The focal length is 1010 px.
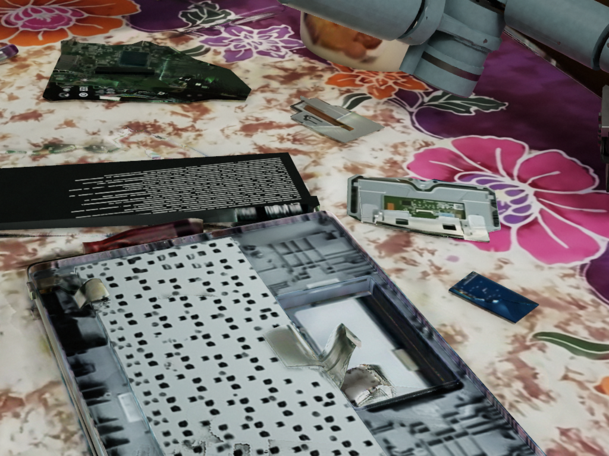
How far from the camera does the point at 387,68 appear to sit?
1.010 m

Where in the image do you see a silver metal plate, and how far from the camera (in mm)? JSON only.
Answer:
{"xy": [313, 109], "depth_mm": 918}

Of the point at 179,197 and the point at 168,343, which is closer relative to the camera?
the point at 168,343

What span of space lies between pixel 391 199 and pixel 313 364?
0.798 ft

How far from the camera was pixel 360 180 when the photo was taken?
82.4 centimetres

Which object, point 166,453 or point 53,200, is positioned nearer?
point 166,453

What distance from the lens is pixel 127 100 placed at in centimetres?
90.8

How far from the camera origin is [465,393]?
592mm

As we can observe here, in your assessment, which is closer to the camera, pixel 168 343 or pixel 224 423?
pixel 224 423

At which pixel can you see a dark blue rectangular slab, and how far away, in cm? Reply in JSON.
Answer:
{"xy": [494, 293], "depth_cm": 70.6}

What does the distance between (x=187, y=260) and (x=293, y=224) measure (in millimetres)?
94

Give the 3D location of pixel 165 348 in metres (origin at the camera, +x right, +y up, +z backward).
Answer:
(-0.082, -0.071, -0.597)

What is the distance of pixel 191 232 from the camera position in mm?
725

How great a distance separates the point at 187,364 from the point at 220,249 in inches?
4.76

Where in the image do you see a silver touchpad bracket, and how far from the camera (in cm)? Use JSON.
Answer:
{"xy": [438, 214], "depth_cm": 79.0}

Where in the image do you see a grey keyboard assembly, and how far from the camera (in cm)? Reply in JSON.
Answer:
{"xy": [134, 356], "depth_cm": 58.8}

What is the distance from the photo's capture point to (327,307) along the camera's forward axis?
2.187 ft

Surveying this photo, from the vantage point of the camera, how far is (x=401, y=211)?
78.2cm

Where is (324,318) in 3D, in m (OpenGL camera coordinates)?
(0.013, -0.059, -0.656)

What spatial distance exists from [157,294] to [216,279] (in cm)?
4.1

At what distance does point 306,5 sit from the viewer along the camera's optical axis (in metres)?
0.784

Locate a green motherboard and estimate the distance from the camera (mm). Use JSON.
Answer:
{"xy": [172, 76], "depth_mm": 955}
